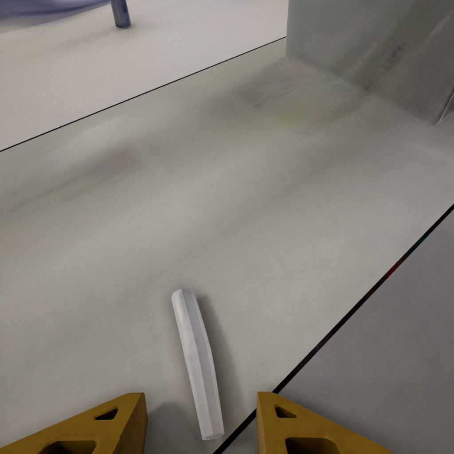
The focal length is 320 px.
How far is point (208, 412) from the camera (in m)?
0.09
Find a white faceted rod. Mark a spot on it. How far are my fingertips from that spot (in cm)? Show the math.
Where the fingertips would meet: pixel (201, 401), depth ≈ 9.2 cm
White faceted rod: pixel (199, 373), depth ≈ 9.3 cm
Forward = object depth − fingertip depth = 9.3 − 9.2 = 0.1 cm
Right of the fingertips ≈ -0.1 cm
Down from the fingertips ≈ -0.8 cm
Total distance = √(forward² + right² + down²) = √(0.1² + (-0.1)² + (-0.8)²) = 0.8 cm
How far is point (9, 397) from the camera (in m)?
0.10
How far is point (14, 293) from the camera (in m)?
0.12
